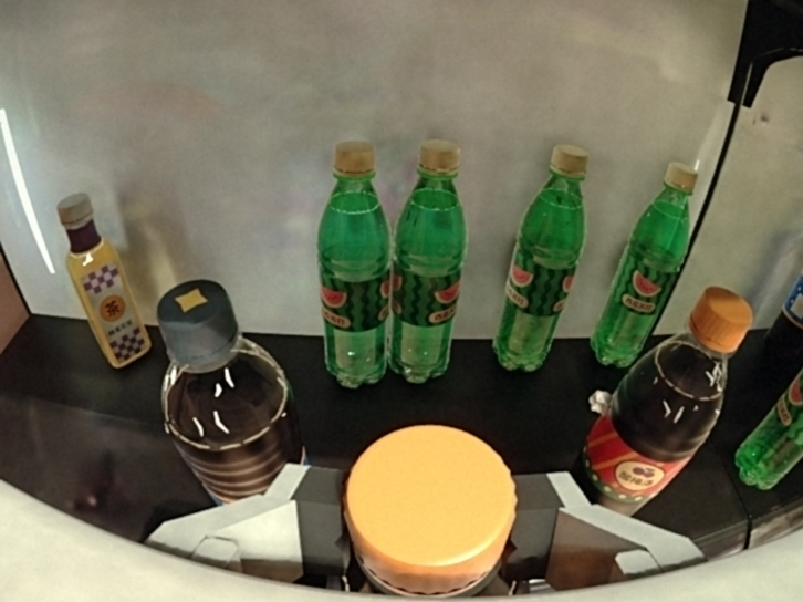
1. Would a 100 millimetres advance of the TCP along its approach vector fall short of the tea bottle located at [113, 289]?
Yes
2. For the next grasp on pixel [331, 186], shift left or shift right?
Left
3. What's the approach distance from the fingertips to the cola bottle located at [637, 412], in mm?
About 114 millimetres
